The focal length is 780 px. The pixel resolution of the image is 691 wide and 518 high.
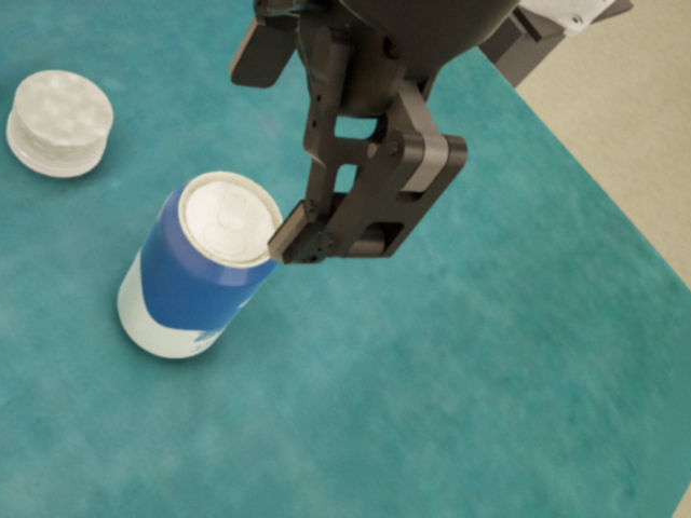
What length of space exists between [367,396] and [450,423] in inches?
2.52

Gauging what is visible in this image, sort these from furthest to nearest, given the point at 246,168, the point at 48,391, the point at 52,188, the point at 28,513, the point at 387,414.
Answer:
the point at 246,168 > the point at 387,414 > the point at 52,188 > the point at 48,391 > the point at 28,513

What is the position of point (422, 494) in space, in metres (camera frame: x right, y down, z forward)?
(0.048, 0.148, 0.494)

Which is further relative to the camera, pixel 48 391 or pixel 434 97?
pixel 434 97

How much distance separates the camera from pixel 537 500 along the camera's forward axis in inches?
21.01

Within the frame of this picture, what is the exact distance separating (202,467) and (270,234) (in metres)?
0.142

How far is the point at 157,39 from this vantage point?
57.3cm

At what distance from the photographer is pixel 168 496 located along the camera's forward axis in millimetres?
421

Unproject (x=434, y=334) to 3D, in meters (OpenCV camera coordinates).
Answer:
(0.064, 0.054, 0.562)

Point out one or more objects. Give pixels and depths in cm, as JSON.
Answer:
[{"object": "drink can", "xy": [206, 260], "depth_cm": 37.1}]

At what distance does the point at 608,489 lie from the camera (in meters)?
0.568

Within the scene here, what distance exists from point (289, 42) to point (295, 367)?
224 mm

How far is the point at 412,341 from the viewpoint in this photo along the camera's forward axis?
54.9cm

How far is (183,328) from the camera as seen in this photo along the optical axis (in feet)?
1.369

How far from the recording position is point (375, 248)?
0.909 ft

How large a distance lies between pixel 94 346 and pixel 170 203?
112 millimetres

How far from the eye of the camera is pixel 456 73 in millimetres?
721

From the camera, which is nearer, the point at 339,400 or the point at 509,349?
the point at 339,400
